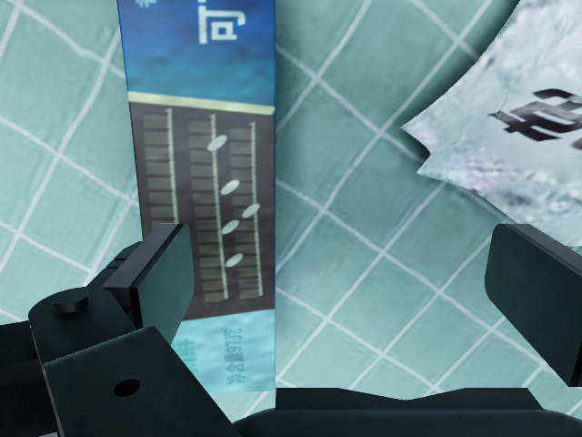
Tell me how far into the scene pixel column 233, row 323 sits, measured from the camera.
approx. 0.158 m
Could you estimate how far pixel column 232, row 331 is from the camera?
approx. 0.159 m
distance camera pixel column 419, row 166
approx. 0.185 m
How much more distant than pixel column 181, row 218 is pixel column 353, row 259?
approx. 0.057 m
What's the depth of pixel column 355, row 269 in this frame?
approx. 0.202 m
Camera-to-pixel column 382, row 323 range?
approx. 0.212 m
